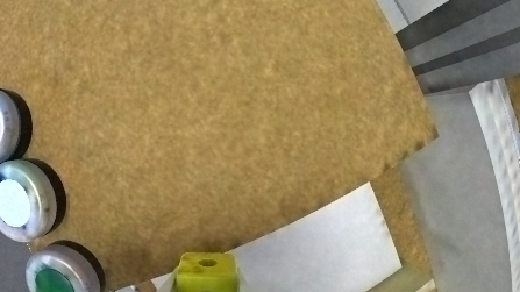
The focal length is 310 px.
the silver button seen at <18, 205> side relative to gripper (left/right) = left
the dark-centred silver button seen at <15, 130> along-axis distance ahead of gripper (millimeters) = 40
tip-to-green button lens seen at <45, 286> offset (millimeters) = 141 to the left / 40 down / 30 forward
end effector lateral offset to the green-centred button seen at <72, 260> (millimeters) = 114 to the left
fingertip approach distance the silver button seen at <18, 205> (millimeters) = 27
TCP advance needed to reach the green-centred button seen at <72, 260> (millimeters) = 39
the dark-centred silver button seen at <15, 130> vert. offset from the gripper axis, wrist cam (millimeters) = 93 up
